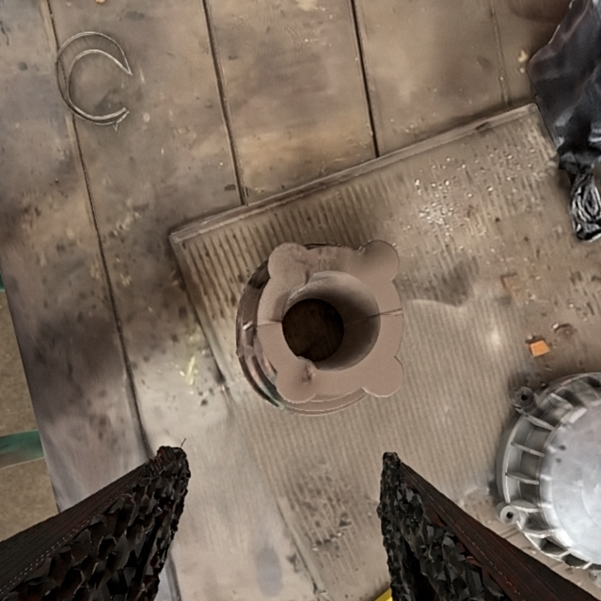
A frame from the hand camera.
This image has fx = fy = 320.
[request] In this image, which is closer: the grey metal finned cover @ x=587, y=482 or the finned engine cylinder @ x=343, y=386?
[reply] The finned engine cylinder
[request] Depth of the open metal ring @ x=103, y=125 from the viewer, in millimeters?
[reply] 318 mm
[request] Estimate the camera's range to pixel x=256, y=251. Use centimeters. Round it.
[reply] 31 cm
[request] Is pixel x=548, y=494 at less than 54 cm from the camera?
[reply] Yes
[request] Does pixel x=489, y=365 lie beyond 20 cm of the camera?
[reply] Yes
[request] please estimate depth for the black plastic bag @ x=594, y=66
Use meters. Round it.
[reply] 0.29 m
